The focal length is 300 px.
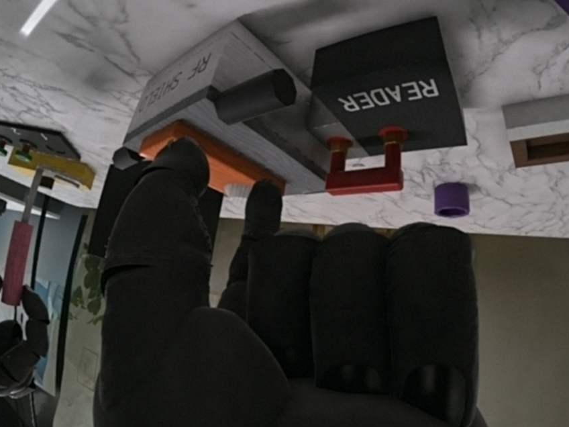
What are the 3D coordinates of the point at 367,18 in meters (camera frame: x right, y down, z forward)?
(0.043, -0.104, 0.132)

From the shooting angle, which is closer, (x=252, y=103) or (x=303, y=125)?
(x=252, y=103)

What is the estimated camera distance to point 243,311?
4.05 inches

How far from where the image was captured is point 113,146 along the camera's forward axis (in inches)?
13.68

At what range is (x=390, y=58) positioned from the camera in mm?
126

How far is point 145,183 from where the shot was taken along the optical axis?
0.073 meters

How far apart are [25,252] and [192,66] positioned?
0.663 feet

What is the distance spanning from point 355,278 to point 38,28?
261 mm

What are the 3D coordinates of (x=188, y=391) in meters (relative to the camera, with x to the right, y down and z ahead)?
(-0.012, 0.022, 0.032)

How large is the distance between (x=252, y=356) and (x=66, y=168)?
1.744ft

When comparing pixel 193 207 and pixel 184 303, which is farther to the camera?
pixel 193 207

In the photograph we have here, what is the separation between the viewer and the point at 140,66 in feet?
0.630

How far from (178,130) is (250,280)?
0.115 metres

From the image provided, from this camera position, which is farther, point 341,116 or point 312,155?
point 312,155

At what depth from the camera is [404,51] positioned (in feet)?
0.400

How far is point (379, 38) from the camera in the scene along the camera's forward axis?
0.438 feet

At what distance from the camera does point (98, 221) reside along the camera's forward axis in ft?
1.276
